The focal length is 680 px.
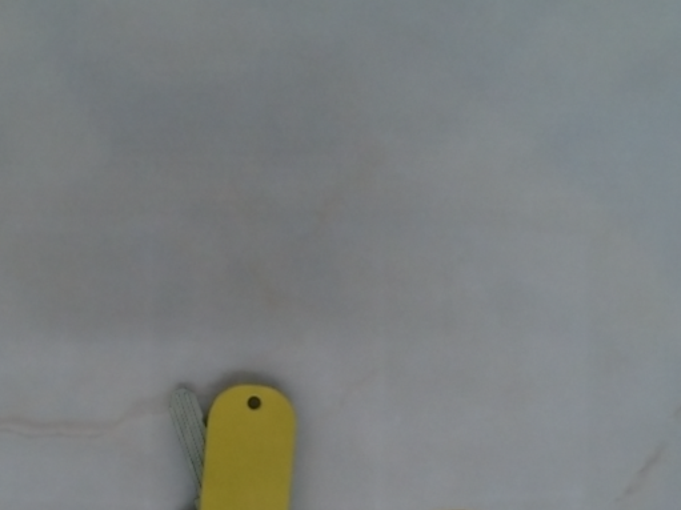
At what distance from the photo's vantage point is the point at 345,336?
0.170 metres

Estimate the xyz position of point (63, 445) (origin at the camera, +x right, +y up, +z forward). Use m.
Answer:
(-0.069, -0.047, 0.155)

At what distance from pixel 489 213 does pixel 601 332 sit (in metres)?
0.046

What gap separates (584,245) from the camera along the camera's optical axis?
0.185m

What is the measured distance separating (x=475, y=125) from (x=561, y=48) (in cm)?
4.2

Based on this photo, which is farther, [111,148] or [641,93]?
[641,93]

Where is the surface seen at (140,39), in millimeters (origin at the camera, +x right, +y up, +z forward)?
(-54, 61, 176)

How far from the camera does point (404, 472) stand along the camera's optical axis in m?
0.166

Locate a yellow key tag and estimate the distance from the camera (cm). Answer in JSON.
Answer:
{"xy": [248, 449], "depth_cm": 15.6}

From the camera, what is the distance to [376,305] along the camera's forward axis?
0.173m

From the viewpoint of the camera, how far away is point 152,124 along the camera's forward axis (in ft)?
0.565

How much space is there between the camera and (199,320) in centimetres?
16.5

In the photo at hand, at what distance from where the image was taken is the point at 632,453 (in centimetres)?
17.7

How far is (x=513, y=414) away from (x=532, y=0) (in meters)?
0.124

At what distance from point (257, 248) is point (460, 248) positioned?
0.053 metres

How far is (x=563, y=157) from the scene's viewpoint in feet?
0.618
